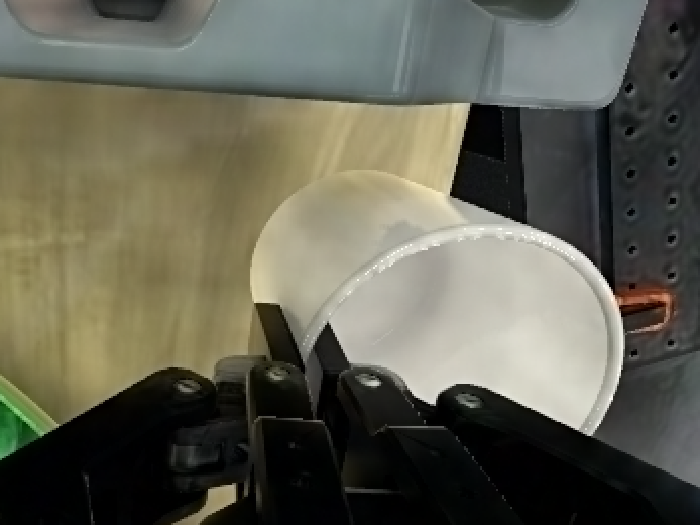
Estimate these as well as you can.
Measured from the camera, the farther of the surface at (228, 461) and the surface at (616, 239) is the surface at (616, 239).
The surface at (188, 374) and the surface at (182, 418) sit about 1.2cm from each other.
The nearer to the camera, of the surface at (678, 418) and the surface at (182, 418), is the surface at (182, 418).
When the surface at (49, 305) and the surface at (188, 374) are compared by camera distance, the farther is the surface at (49, 305).
